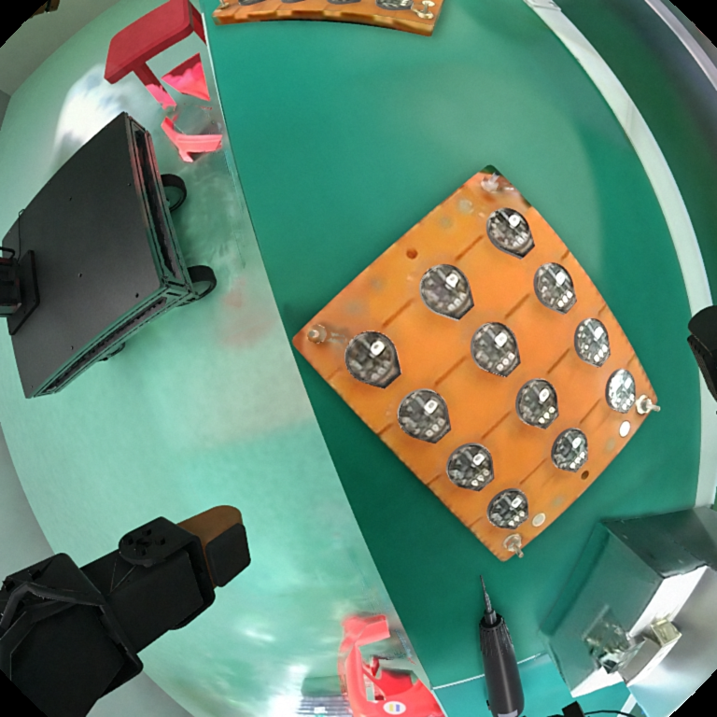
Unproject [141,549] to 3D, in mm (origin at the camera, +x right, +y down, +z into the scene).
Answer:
(-67, 59, 73)

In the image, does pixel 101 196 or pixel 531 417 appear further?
pixel 101 196

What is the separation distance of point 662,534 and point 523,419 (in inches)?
6.68

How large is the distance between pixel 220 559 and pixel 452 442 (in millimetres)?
123

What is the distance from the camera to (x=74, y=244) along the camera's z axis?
52.0cm

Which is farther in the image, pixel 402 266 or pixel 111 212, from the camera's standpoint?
pixel 111 212

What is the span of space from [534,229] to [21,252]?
1136mm

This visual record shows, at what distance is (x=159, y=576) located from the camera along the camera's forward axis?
72 mm

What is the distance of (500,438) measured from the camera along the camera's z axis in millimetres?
161

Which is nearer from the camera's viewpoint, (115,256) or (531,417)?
(531,417)

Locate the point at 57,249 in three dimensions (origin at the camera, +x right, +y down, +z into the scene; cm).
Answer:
(-73.2, -26.4, 52.3)

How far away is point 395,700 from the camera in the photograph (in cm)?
54.9

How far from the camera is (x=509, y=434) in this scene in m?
0.161

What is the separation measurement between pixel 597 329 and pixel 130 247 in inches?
28.44

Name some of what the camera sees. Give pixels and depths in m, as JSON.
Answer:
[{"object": "red stool", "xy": [151, 84], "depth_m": 0.663}, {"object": "black electric screwdriver", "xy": [500, 691], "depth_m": 0.157}, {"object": "round circuit board assembly", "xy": [535, 402], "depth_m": 0.156}]

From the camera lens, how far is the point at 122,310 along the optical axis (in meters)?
0.523

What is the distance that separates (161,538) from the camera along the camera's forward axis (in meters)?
0.081

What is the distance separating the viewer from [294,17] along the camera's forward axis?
0.154 meters
